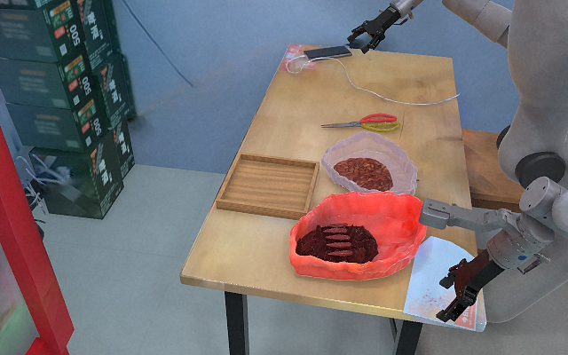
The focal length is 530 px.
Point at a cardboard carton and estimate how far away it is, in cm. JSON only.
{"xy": [63, 129], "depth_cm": 207.9}
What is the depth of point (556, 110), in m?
1.108
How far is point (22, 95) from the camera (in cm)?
202.0
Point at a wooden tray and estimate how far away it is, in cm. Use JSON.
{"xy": [264, 159], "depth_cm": 134.9}
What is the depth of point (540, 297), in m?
1.427
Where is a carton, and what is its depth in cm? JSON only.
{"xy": [73, 179], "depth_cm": 217.9}
